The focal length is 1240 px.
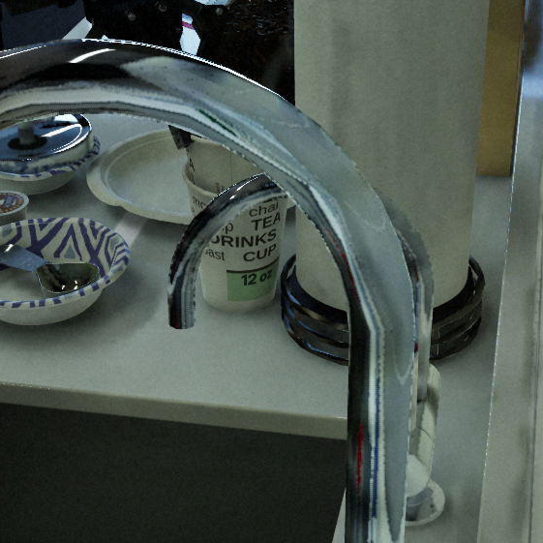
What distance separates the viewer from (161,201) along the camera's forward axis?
1182mm

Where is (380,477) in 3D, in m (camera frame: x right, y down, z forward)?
(0.046, 0.086, 0.518)

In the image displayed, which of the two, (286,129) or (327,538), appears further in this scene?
(327,538)

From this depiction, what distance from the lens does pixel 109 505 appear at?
97.0cm

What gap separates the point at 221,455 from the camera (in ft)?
3.025

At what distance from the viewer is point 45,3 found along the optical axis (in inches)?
39.56

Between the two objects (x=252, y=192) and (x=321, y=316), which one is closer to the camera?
(x=252, y=192)

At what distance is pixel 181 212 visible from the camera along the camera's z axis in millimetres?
1161

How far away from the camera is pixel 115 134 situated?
1.331 metres

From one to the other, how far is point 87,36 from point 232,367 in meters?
0.270

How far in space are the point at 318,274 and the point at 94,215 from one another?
0.318 m

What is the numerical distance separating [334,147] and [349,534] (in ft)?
0.607

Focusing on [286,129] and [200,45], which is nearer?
[286,129]

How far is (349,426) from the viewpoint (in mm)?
515

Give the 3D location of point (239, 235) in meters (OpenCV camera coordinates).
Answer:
(-0.025, -0.028, 0.957)

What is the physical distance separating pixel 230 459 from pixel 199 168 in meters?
0.219

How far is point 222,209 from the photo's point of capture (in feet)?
2.262
